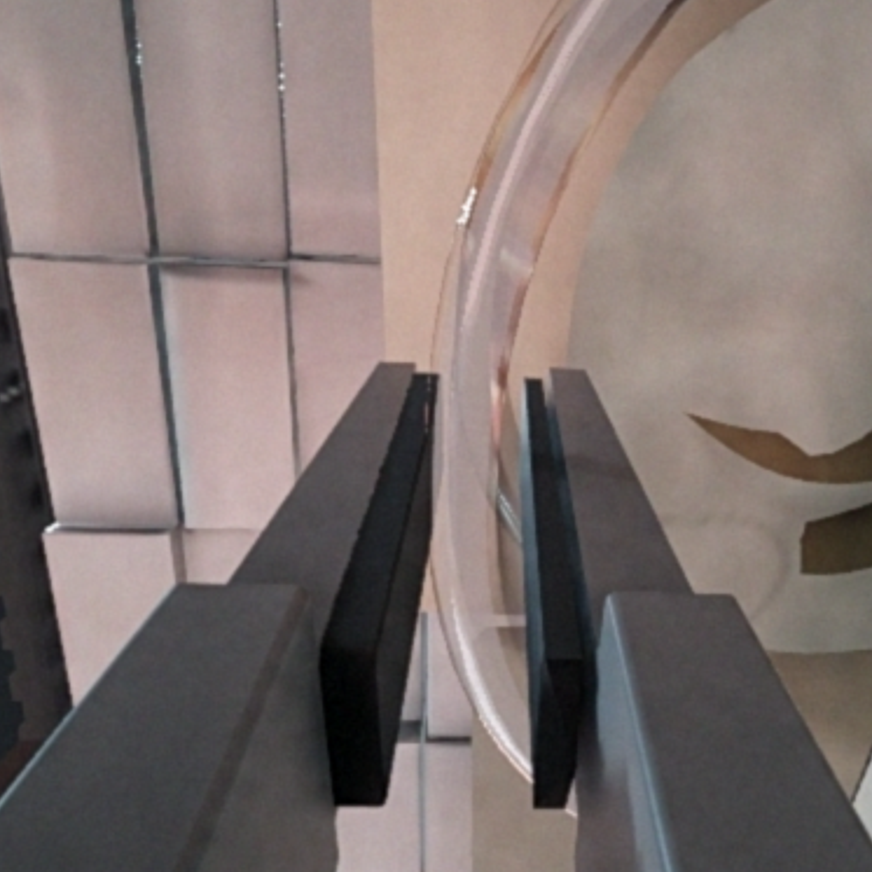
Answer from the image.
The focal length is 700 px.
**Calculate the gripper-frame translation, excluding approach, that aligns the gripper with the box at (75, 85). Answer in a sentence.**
Translate 19.2 cm left and 4.2 cm up.

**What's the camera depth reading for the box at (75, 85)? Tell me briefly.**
Maybe 31.9 cm.

